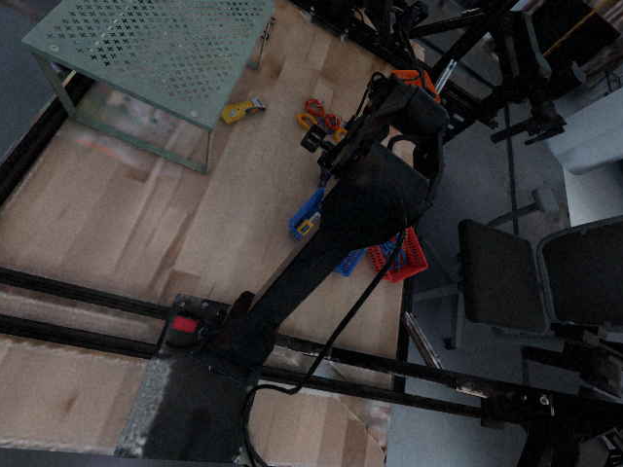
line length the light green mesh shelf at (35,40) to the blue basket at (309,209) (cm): 45
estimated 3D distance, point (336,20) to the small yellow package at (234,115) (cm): 46
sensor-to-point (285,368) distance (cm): 50
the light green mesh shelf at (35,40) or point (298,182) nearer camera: light green mesh shelf at (35,40)
